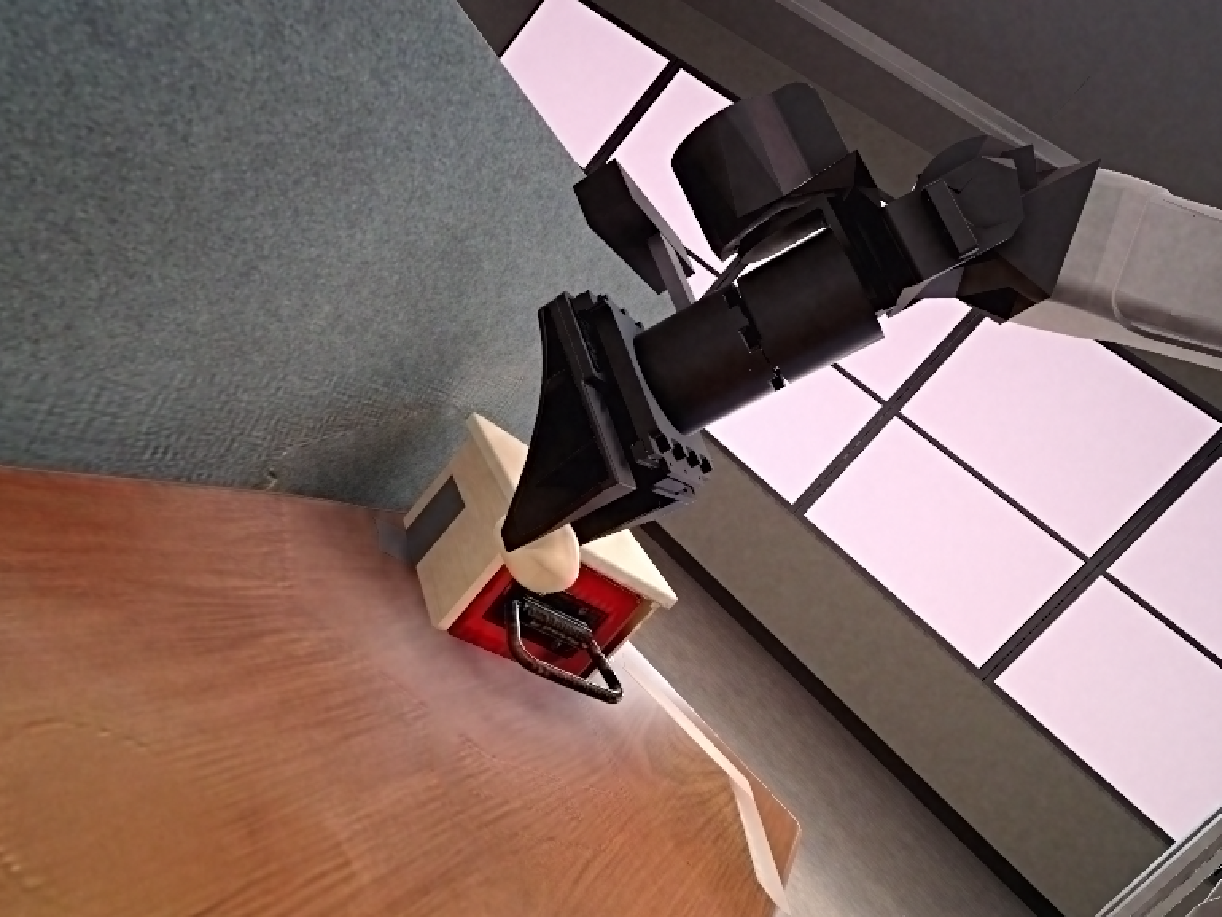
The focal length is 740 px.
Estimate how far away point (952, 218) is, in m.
0.292
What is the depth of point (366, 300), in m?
0.430
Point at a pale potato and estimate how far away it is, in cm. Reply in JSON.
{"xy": [548, 554], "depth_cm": 36.6}
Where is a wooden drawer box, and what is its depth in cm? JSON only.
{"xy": [473, 489], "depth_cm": 51.8}
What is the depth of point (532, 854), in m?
0.360
